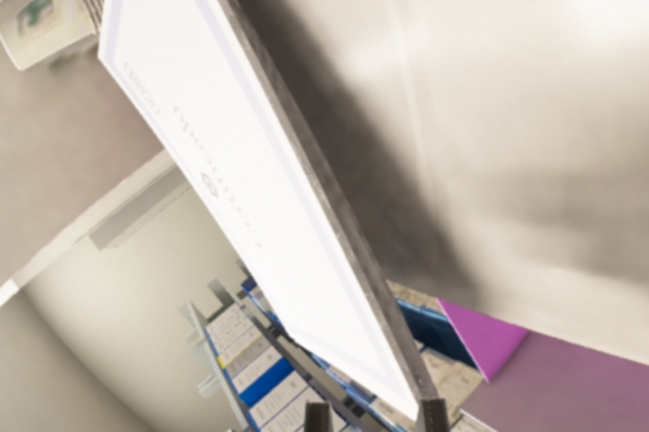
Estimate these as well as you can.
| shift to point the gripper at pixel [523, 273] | right: 5.9 centimeters, up: 1.4 centimeters |
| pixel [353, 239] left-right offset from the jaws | left: 0.7 centimeters |
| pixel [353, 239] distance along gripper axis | 6.9 centimeters |
